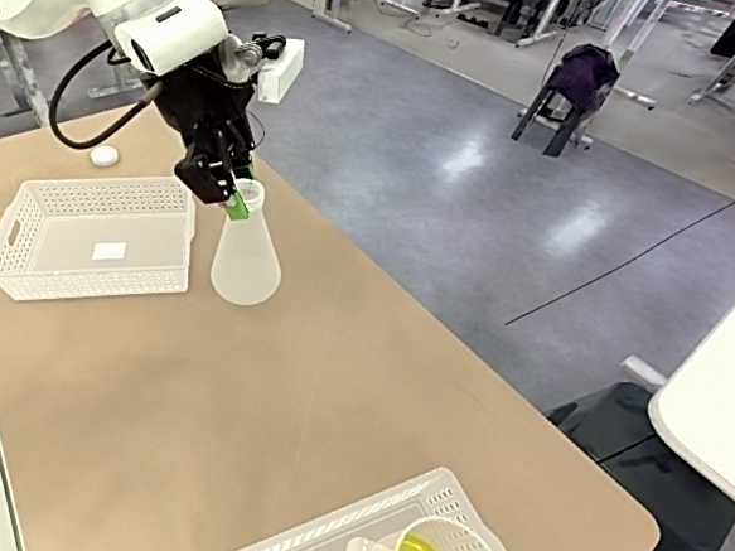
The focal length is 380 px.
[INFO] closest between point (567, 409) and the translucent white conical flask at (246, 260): The translucent white conical flask at (246, 260)
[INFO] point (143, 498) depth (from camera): 378 millimeters
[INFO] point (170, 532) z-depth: 371 millimeters
